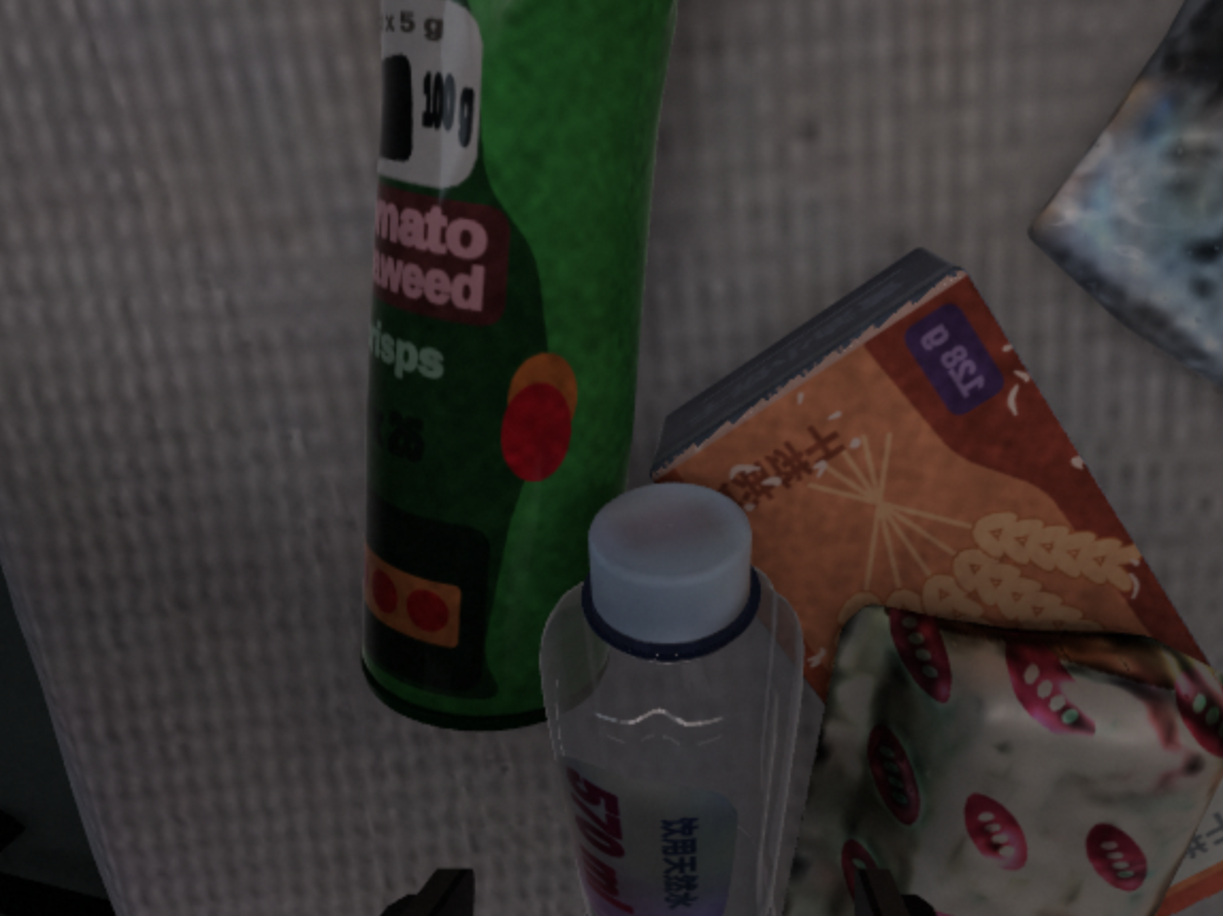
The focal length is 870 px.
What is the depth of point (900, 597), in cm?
22.6
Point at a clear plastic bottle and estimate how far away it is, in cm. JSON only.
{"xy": [650, 851], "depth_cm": 19.0}
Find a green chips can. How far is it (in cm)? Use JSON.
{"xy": [533, 148], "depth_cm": 17.8}
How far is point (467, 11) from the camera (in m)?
0.170
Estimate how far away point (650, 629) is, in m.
0.175
